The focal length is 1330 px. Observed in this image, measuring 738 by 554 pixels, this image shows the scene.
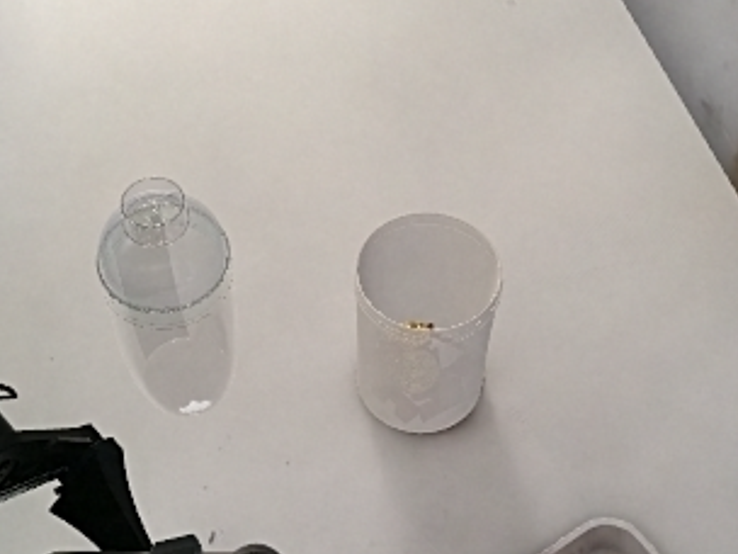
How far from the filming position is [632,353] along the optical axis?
0.999 metres

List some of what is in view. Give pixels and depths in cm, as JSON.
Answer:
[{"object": "clear shaker cap", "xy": [190, 253], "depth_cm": 81.8}, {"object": "plastic cup", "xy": [452, 285], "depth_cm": 95.1}, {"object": "clear cup", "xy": [195, 377], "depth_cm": 90.4}]

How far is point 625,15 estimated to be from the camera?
120.2cm

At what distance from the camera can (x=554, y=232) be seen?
1.063 metres

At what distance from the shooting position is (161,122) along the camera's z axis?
1124 millimetres

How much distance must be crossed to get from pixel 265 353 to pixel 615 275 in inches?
11.00

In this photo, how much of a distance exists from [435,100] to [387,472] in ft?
1.166

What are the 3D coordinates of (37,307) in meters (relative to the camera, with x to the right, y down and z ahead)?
(-0.255, 0.023, 1.016)

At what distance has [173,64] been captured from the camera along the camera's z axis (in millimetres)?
1163

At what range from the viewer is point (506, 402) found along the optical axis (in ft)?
3.194

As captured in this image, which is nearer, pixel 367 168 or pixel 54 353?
pixel 54 353

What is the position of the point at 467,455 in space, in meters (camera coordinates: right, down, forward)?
(0.070, 0.128, 0.948)

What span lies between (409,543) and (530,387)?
0.506ft

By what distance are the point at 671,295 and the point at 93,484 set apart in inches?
19.84

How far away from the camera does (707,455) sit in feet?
3.119

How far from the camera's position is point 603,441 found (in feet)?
3.137

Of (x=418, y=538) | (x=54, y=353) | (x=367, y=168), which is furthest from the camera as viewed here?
(x=367, y=168)

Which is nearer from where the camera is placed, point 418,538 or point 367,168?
point 418,538
